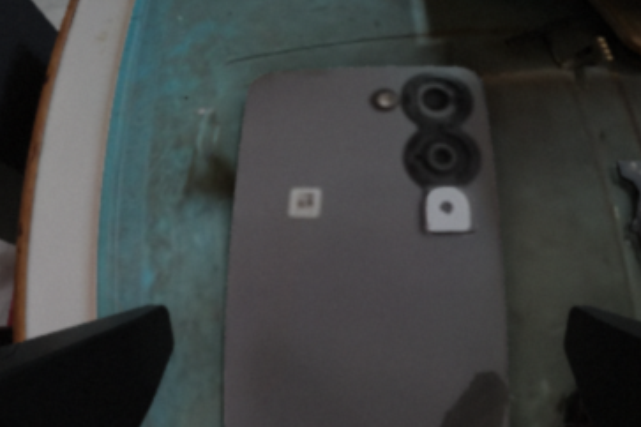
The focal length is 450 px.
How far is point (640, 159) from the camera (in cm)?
12.6
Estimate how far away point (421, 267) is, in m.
0.11
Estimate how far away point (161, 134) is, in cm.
13.0
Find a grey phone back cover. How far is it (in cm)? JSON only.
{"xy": [318, 307], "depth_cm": 11.2}
